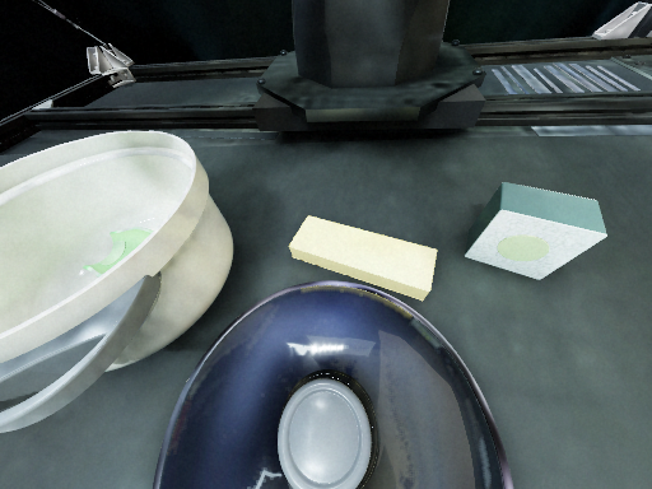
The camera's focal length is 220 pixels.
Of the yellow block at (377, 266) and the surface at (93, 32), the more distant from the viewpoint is the surface at (93, 32).
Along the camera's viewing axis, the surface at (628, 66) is 25.7 centimetres out.
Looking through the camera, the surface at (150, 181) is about 13.8 centimetres away.
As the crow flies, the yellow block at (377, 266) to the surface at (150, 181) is 15.0 centimetres.
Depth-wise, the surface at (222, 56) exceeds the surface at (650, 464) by 31.0 centimetres.
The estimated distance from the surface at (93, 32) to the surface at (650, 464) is 67.0 centimetres.
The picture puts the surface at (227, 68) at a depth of 34.5 centimetres.
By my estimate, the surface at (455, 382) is 8.0 centimetres from the camera.
